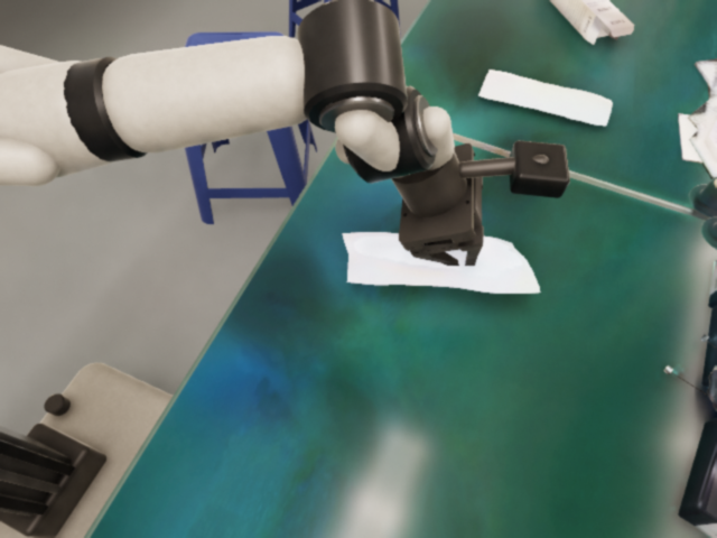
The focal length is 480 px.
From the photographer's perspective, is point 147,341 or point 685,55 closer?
point 685,55

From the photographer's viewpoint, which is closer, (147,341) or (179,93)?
(179,93)

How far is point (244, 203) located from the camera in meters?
1.562

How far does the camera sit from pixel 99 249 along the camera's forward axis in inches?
57.88

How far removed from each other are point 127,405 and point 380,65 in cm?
98.1

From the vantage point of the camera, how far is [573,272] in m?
0.545

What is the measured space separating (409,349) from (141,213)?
1312mm

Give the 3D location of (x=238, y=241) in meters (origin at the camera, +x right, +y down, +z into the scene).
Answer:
(-0.371, -0.085, 1.481)

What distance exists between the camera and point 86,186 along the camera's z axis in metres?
1.606

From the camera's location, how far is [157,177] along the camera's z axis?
162.5cm

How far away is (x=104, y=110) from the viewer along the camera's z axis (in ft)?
0.956

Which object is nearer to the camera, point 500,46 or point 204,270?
point 500,46

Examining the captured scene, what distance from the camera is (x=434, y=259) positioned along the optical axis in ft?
1.510

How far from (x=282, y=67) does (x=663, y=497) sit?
467mm

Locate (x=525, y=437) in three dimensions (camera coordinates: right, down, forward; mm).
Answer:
(157, 158, 450)

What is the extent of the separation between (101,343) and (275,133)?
735 mm

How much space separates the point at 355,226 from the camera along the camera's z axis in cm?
58.3
